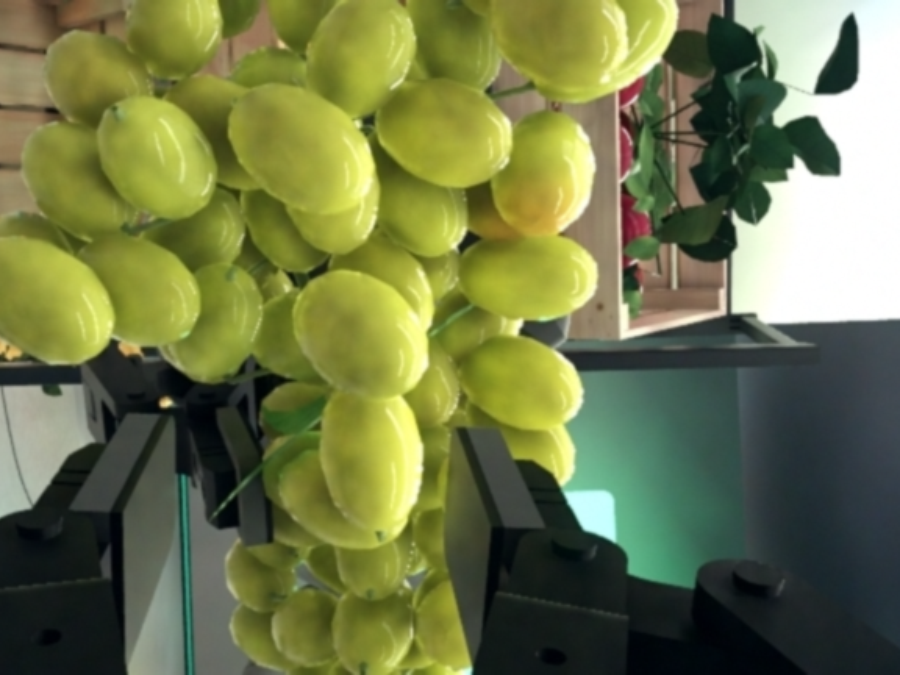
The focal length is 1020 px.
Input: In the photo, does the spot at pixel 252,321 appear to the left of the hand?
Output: Yes
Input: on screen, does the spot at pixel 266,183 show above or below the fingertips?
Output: Above
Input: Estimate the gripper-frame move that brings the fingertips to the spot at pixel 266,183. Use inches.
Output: Left by 0.3 in, up by 1.7 in, forward by 1.2 in
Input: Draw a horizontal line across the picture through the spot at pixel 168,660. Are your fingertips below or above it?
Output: Above
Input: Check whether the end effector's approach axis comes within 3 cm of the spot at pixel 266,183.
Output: No
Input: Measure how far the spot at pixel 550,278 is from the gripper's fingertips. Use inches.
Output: 2.9 in
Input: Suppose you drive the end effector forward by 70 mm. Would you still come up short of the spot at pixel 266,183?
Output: No
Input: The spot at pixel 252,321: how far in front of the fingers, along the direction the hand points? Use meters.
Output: 0.048 m
